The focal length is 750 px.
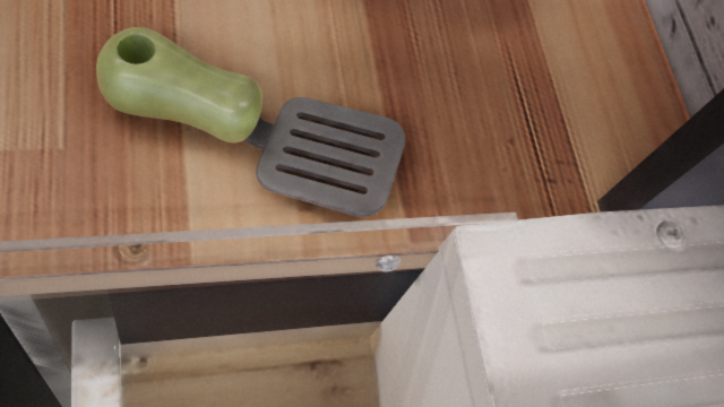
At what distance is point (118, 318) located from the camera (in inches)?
9.14

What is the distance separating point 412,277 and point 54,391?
193mm

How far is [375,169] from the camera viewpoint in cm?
20.8

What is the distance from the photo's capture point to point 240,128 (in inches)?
7.86

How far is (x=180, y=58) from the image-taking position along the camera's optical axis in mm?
197

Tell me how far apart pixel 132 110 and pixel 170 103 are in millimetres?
11

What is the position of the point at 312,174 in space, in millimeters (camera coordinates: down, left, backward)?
(-8, 14, -208)

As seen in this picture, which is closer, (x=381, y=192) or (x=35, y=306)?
(x=381, y=192)

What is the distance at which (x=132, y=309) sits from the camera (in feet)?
0.743

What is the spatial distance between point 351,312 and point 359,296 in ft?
0.057

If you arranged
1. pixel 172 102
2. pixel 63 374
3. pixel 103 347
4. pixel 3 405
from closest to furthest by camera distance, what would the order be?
pixel 172 102 → pixel 103 347 → pixel 63 374 → pixel 3 405

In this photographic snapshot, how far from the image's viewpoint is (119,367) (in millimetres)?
253

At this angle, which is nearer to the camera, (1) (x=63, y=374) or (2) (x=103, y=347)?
(2) (x=103, y=347)

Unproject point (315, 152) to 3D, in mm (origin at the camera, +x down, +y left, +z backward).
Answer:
(-14, 13, -210)

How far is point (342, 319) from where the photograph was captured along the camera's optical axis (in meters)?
0.272

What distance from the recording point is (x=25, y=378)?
25.97 inches

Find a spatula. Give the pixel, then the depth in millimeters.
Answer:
(178, 88), 195 millimeters
